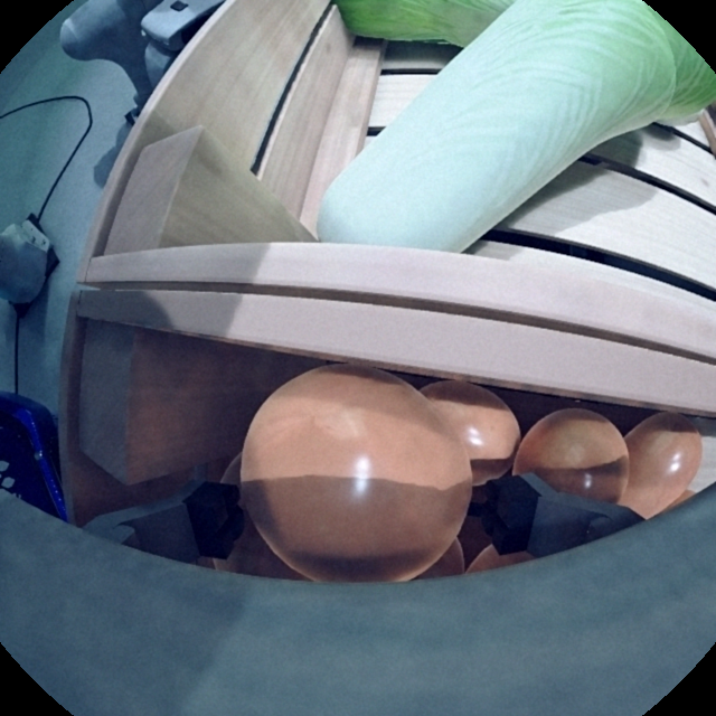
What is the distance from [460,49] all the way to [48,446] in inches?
19.43

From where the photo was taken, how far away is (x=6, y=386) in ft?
1.363

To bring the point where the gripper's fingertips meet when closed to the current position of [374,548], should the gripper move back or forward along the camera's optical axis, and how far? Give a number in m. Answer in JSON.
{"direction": "back", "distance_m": 0.034}

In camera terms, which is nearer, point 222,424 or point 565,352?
point 565,352

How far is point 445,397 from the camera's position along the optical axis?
11.9 cm

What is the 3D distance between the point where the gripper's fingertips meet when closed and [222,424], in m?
0.049

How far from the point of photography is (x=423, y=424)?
0.062 meters

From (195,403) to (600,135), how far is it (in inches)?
6.94

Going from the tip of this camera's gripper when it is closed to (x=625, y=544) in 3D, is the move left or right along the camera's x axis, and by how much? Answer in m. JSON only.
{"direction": "right", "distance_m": 0.039}

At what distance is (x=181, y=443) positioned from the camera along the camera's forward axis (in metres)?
0.073

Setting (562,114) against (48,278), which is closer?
(562,114)

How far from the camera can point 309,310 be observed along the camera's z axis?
0.040 metres

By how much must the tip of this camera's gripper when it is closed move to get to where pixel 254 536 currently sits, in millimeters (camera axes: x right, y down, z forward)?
(-39, 22, 13)

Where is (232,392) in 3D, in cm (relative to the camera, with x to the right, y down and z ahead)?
(-3.9, 1.1, 9.3)

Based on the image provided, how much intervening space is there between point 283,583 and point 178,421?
2.12 inches

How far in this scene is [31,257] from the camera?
381 millimetres

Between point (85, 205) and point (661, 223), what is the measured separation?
0.917 m

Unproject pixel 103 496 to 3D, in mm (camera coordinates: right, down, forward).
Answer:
(-79, 43, 68)

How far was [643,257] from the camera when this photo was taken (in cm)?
12.7

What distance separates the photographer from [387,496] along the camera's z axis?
52 mm

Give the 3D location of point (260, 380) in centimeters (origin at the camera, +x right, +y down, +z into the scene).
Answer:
(-3.5, 0.8, 10.8)

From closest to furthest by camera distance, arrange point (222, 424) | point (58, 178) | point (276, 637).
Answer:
point (276, 637) → point (222, 424) → point (58, 178)

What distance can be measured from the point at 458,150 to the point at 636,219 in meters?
0.147

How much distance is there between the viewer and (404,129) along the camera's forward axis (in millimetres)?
93

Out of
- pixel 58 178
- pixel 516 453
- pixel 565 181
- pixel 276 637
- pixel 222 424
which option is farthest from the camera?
pixel 58 178

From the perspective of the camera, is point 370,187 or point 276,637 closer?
point 276,637

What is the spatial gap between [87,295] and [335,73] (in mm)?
221
